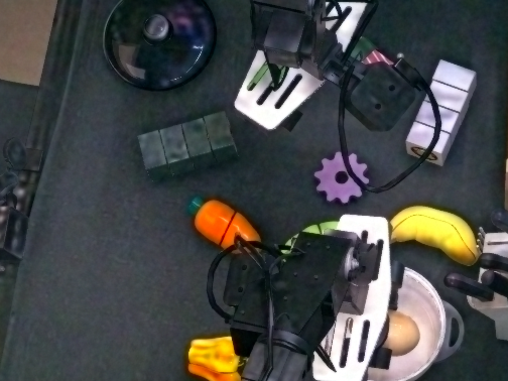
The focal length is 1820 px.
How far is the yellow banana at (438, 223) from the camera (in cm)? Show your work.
Real size ≈ 3.5 cm
Edge pixels: (432, 246), (442, 210)
Apparent size = sqrt((442 - 432)^2 + (246 - 210)^2) = 37 px
Depth = focal length * real size / apparent size = 1820 * 3.5 / 37 = 172.2 cm
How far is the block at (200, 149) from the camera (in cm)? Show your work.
Real size ≈ 4.9 cm
Edge pixels: (192, 121), (205, 166)
Apparent size = sqrt((205 - 192)^2 + (166 - 121)^2) = 47 px
Depth = focal length * real size / apparent size = 1820 * 4.9 / 47 = 189.7 cm
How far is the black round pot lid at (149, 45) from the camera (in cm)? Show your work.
Real size ≈ 11.6 cm
Edge pixels: (102, 45), (215, 45)
Apparent size = 215 - 102 = 113 px
Depth = focal length * real size / apparent size = 1820 * 11.6 / 113 = 186.8 cm
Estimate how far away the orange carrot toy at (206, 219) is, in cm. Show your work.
Real size ≈ 3.5 cm
Edge pixels: (200, 232), (216, 200)
Apparent size = sqrt((216 - 200)^2 + (232 - 200)^2) = 36 px
Depth = focal length * real size / apparent size = 1820 * 3.5 / 36 = 176.9 cm
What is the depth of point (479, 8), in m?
1.820
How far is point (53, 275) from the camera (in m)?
1.807
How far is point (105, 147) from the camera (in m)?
1.834
